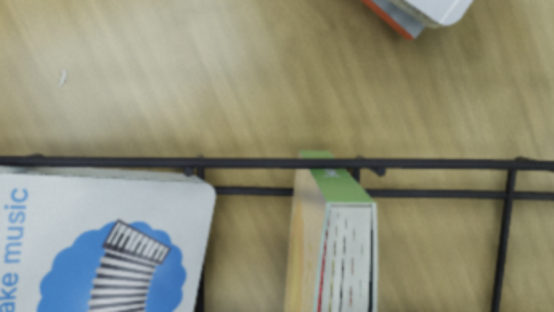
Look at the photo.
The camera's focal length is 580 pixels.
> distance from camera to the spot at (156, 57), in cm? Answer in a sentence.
The spot at (156, 57) appears at a camera distance of 24.3 cm.
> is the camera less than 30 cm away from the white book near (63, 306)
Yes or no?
Yes.
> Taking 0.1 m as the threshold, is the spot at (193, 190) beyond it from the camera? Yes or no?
Yes.
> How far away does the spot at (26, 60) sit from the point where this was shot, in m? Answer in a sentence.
In this image, the depth of the spot at (26, 60) is roughly 0.242 m.
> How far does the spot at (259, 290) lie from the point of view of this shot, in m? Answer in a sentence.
Measured from the camera, the spot at (259, 290) is 0.259 m away.
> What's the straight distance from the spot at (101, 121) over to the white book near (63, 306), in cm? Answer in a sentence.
The direct distance between the spot at (101, 121) and the white book near (63, 306) works out to 7.9 cm.
